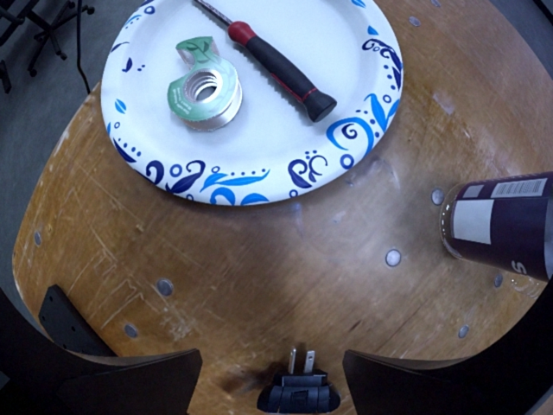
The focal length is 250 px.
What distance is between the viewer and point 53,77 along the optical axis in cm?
93.7

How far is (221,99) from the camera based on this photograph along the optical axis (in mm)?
149

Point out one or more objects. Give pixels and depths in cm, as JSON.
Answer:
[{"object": "green tape dispenser", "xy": [210, 70], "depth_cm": 14.9}, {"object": "black power adapter", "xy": [313, 392], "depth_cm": 14.6}]

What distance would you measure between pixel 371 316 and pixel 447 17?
32.3cm

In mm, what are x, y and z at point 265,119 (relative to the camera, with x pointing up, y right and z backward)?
(64, -8, -173)

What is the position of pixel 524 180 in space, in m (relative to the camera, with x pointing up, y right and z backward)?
(0.016, 0.143, -0.090)

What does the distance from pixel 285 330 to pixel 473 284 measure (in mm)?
180

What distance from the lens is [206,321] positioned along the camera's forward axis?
176 millimetres

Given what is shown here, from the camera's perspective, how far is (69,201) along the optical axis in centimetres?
17.8

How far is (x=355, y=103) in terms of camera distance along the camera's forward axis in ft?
0.54

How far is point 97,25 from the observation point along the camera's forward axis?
0.93m

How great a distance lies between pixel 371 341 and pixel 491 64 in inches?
12.61

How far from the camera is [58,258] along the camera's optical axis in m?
0.18

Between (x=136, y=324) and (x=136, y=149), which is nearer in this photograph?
(x=136, y=149)

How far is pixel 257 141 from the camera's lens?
17.3cm

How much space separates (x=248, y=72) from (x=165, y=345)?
9.37 inches
